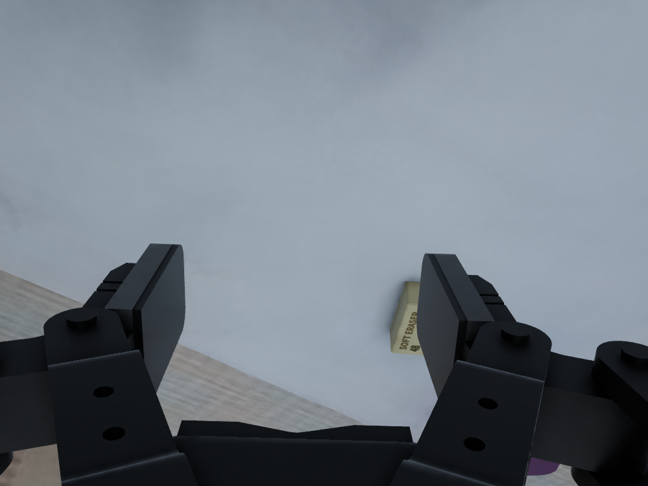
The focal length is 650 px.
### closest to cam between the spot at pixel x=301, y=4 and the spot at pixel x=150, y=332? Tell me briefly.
That would be the spot at pixel x=150, y=332.

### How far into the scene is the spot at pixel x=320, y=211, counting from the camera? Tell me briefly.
That's 269 millimetres.

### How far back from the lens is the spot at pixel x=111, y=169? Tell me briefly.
About 254 millimetres.

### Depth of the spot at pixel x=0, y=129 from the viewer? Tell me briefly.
The camera is 241 millimetres from the spot at pixel x=0, y=129.

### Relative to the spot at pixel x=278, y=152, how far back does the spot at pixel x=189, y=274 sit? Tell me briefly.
57 millimetres.

